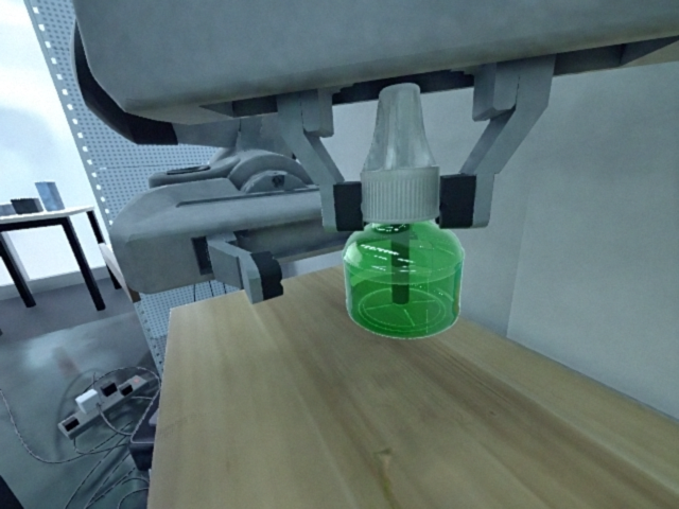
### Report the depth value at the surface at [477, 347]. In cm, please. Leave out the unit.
24.9

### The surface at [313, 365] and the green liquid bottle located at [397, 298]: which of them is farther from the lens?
surface at [313, 365]

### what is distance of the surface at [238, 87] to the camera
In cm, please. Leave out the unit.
7.8

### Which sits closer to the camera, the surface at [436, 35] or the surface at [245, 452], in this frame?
surface at [436, 35]

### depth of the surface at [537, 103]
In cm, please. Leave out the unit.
7.0

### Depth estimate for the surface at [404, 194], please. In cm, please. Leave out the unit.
8.1

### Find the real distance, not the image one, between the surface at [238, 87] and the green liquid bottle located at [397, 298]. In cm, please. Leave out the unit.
8.1

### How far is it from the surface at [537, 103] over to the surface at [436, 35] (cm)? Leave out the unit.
3.3

